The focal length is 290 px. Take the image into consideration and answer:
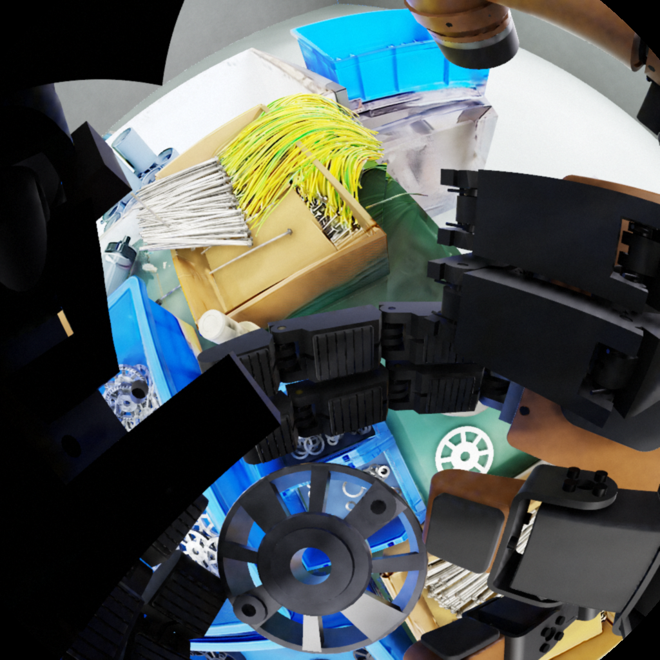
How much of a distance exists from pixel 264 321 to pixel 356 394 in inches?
9.78

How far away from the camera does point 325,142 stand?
361 mm

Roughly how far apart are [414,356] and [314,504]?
0.265 ft

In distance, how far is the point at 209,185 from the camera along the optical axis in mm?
396

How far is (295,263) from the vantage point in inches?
14.53

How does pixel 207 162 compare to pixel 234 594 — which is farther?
pixel 207 162

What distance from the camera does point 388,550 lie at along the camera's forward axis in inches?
9.81

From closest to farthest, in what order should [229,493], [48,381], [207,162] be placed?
[48,381] → [229,493] → [207,162]

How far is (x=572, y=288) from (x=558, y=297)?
4.4cm

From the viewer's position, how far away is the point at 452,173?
0.248 feet

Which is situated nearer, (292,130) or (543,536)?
(543,536)

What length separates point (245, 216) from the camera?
0.402m

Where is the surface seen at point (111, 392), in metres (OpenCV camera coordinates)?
(-0.332, 0.096, 0.355)

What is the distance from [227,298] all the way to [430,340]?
0.344 m

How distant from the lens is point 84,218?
0.038 ft

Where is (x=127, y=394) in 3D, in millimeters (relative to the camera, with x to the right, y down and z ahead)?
(-312, 100, 371)

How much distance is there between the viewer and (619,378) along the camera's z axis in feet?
0.148
